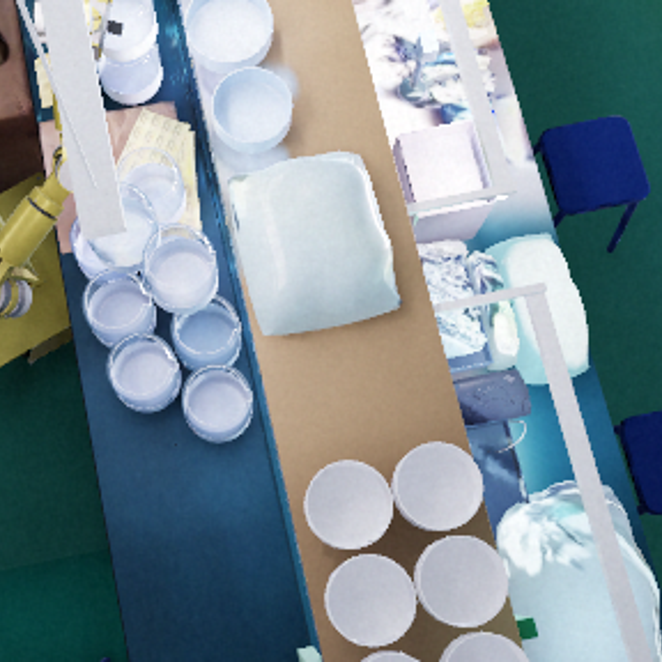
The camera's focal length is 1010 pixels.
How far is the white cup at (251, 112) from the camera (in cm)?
236.8
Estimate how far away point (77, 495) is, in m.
3.308
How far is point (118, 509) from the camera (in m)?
2.560
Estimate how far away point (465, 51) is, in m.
2.379
